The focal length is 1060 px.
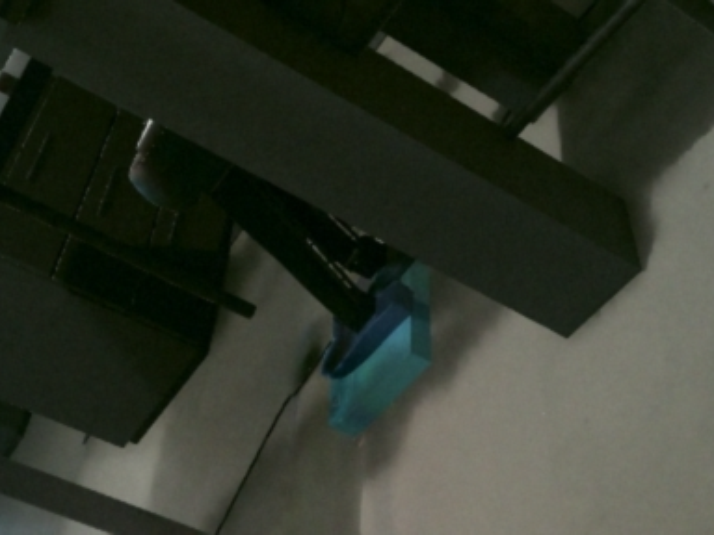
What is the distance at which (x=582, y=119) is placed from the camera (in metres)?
1.58

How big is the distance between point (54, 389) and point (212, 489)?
846 mm

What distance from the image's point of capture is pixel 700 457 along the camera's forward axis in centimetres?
103.5

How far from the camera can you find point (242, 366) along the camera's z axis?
256.2 centimetres

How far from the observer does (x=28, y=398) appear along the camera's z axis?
3.01m

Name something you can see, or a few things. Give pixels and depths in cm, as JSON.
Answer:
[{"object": "teal box", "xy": [346, 394], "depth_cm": 179.9}]

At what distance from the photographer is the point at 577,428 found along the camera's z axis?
1.24 metres

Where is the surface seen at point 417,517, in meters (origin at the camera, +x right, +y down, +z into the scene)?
(0.084, 0.349, 1.480)

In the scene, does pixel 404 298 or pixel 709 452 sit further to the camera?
pixel 404 298

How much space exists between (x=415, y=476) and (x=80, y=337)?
60.93 inches

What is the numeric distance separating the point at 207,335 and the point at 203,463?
1.756 ft

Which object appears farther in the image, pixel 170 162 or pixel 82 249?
pixel 82 249

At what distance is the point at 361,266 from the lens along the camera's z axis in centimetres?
180.5

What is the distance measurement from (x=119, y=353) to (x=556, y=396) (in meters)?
1.81

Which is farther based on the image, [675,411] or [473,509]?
[473,509]

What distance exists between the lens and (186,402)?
2.87m

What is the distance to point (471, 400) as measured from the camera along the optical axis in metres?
1.49

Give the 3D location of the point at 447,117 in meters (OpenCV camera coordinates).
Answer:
(0.105, -0.175, 1.234)
